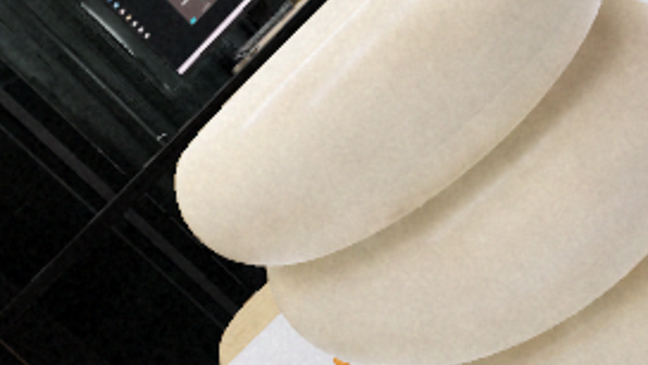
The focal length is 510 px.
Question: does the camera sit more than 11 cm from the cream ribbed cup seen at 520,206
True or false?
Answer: false

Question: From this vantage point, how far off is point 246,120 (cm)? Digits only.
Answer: 8.2

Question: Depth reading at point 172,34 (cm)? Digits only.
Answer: 142.2

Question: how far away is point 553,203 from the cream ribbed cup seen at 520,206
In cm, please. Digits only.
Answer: 0.4

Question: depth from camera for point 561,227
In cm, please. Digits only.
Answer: 8.1

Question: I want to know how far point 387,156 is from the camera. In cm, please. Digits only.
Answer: 7.5

